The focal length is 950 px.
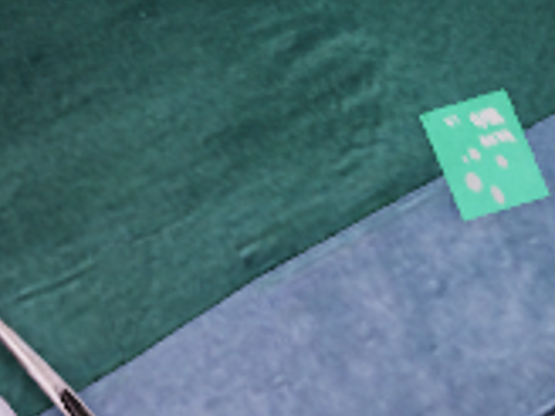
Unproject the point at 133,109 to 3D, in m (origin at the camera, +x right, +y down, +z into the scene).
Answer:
(-0.110, -0.075, 0.722)

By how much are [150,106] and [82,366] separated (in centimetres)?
20.8

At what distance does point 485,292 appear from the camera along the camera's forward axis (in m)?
0.85

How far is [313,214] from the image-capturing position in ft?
2.56

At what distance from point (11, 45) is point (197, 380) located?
282mm

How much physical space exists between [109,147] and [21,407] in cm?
20.4

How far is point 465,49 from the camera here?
90.0cm

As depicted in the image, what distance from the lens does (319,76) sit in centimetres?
81.5

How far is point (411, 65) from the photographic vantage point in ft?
2.84

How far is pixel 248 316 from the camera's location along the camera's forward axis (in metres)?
0.73

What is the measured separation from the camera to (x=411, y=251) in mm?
821

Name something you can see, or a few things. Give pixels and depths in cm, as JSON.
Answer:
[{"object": "green packet", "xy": [485, 177], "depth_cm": 86.9}]

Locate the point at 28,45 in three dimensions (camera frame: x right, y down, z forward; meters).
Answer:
(-0.183, -0.121, 0.691)

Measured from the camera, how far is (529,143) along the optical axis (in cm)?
91.2
